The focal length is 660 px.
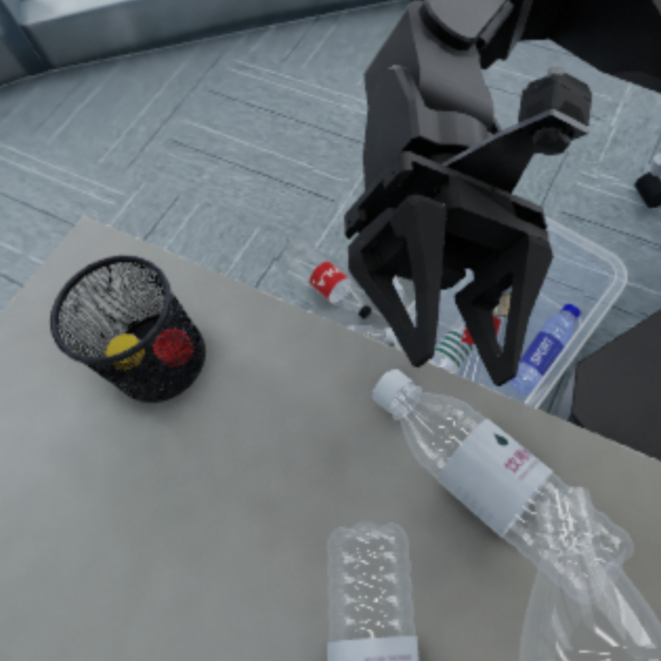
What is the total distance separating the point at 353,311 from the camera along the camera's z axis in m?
1.442

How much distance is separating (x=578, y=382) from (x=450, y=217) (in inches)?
31.30

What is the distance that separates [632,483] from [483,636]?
157 mm

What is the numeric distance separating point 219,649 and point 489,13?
492mm

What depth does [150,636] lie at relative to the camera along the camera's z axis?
50.4 cm

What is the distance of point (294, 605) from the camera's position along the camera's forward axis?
0.496 metres

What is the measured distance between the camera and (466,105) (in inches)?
15.52

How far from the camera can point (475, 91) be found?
40.3 cm

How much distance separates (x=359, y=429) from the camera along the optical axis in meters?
0.545

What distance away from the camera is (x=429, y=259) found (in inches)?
12.47

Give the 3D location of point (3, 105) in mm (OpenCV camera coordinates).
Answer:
(-907, -630, 1906)

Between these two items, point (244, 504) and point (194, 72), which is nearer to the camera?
point (244, 504)

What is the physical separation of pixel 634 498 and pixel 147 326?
0.433 metres

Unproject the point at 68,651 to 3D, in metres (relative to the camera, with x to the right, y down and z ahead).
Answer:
(-0.186, 0.230, 0.510)

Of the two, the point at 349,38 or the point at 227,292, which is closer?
the point at 227,292

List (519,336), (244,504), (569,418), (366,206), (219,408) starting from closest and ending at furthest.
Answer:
(519,336) → (366,206) → (244,504) → (219,408) → (569,418)

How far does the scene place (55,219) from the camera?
5.544ft
